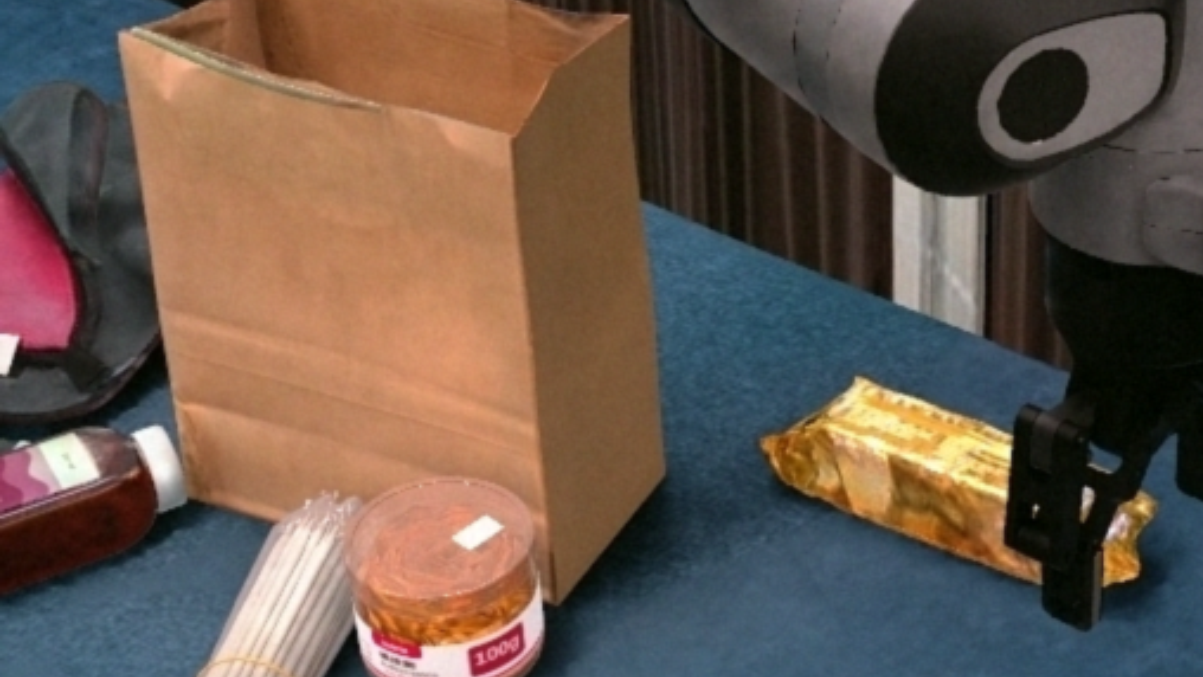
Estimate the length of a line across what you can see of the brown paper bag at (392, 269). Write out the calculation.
Physical size ≈ 22.6 cm
Endpoints: (156, 290), (645, 247)
Apparent size = sqrt((645 - 156)^2 + (290 - 247)^2) = 491 px
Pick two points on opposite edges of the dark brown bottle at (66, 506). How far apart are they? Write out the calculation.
Physical size ≈ 6.3 cm
Endpoints: (42, 440), (86, 562)
Apparent size = sqrt((86 - 42)^2 + (562 - 440)^2) = 130 px
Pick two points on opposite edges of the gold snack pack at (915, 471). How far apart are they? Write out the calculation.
Physical size ≈ 6.0 cm
Endpoints: (893, 529), (940, 410)
Apparent size = sqrt((940 - 893)^2 + (529 - 410)^2) = 128 px
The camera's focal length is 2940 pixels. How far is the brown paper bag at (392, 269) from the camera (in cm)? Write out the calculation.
Distance = focal length * physical size / apparent size = 2940 * 22.6 / 491 = 135.3 cm
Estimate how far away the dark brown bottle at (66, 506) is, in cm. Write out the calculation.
Distance = focal length * physical size / apparent size = 2940 * 6.3 / 130 = 142.5 cm
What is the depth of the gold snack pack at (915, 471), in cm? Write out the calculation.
Distance = focal length * physical size / apparent size = 2940 * 6.0 / 128 = 137.8 cm
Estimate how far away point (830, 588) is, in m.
1.344
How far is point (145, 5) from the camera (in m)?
1.817
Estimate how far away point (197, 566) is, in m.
1.376
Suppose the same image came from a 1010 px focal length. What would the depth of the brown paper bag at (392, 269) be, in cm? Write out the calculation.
Distance = focal length * physical size / apparent size = 1010 * 22.6 / 491 = 46.5 cm
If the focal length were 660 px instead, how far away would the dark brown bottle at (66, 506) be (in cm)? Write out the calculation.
Distance = focal length * physical size / apparent size = 660 * 6.3 / 130 = 32.0 cm
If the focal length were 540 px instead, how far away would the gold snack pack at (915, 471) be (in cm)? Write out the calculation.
Distance = focal length * physical size / apparent size = 540 * 6.0 / 128 = 25.3 cm
